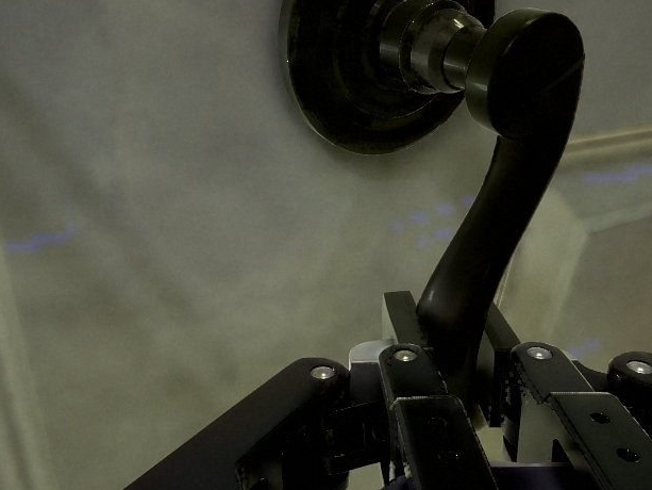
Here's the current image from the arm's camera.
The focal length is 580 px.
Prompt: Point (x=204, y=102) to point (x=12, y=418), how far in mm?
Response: 103 mm

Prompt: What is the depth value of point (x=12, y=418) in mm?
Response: 160 mm

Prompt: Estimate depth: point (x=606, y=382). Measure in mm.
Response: 124 mm

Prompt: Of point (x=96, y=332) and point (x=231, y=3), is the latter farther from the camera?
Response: no

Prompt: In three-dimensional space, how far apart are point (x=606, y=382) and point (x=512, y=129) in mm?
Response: 57 mm

